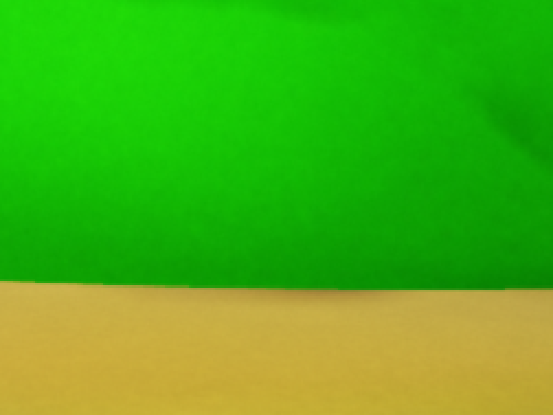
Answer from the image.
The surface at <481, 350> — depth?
Approximately 0.084 m.
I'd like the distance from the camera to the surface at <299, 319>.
Approximately 0.099 m.
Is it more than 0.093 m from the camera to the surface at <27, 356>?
Nope.
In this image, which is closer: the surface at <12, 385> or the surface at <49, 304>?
The surface at <12, 385>.
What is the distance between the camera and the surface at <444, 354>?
Approximately 0.082 m.
